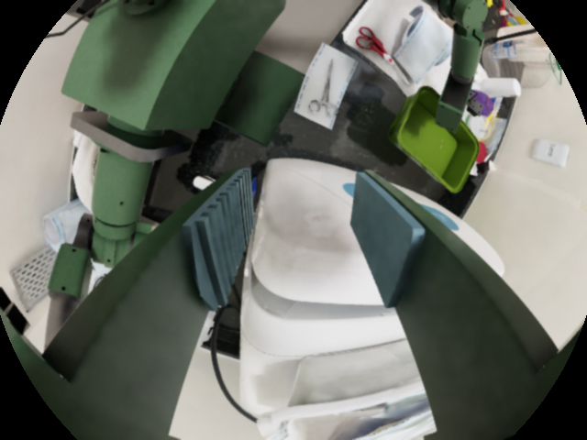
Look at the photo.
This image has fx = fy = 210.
What is the distance between the camera and the surface at x=242, y=247, in m? No need to be exact. Tell me briefly.
Maybe 0.07 m.
How far from the camera would you say the white blue pouch roll located at x=420, y=57 is, in m? No need to be exact. Tell me briefly.
Its depth is about 0.34 m.
Say how far the white cylinder located at x=491, y=84 is from the green plastic box located at x=448, y=152. Give it in m. No need to be exact. Tell me briefly.
It's about 0.39 m.
How far is the white cylinder located at x=491, y=84 from me, looking through this camera, in m? No need to be exact. Tell me briefly.
0.38 m or so.
does the green plastic box located at x=448, y=152 sit further than 0.72 m away from the lens
Return a boolean.
False
depth from camera for the surface at x=299, y=84
Give it in m. No need to be exact. Tell me briefly.
Its depth is about 0.92 m.
Less than 0.41 m between the lens and the surface at x=348, y=299? Return a boolean.
True
